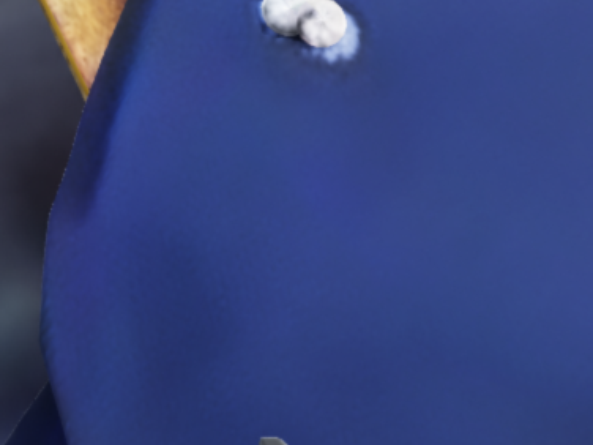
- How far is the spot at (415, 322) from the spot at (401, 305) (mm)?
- 7 millimetres
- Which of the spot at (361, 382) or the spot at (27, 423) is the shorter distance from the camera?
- the spot at (361, 382)
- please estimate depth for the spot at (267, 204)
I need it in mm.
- 268 millimetres
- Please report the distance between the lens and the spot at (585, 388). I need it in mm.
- 277 millimetres
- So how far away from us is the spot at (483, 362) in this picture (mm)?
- 274 millimetres
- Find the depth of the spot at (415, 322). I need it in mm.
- 272 millimetres
